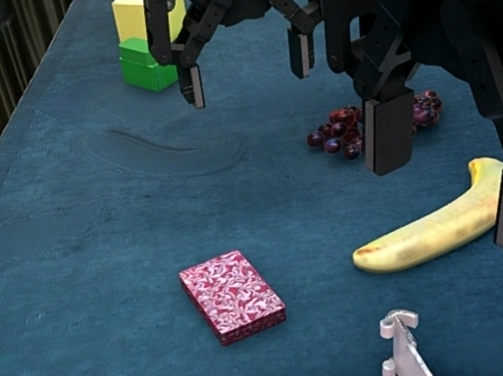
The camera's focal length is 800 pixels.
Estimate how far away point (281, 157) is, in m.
0.853
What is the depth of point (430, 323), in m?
0.624
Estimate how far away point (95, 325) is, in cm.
69.0
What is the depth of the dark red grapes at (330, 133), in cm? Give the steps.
Actual span ≈ 5.3 cm
Edges: (309, 134), (360, 132)
Apparent span = √((360 − 309)² + (134 − 132)²) = 51 px
Depth = focal length × actual span ÷ apparent span = 800 × 5.3 ÷ 51 = 83.1 cm
